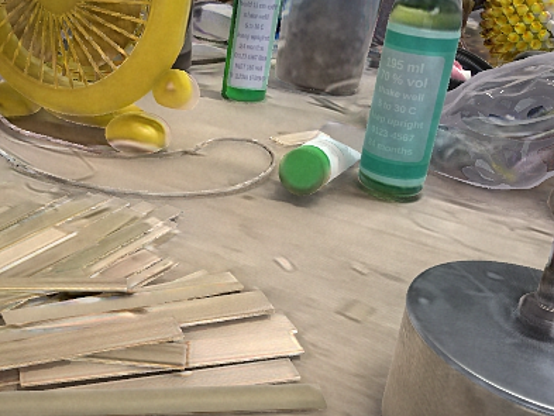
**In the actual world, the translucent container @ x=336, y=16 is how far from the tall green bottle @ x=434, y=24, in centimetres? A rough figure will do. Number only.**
26

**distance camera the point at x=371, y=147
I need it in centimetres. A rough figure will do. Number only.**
51

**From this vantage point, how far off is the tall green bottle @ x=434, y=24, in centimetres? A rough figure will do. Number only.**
46

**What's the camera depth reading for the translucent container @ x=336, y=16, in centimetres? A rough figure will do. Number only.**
71

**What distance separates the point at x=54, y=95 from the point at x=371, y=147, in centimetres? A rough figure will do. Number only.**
25

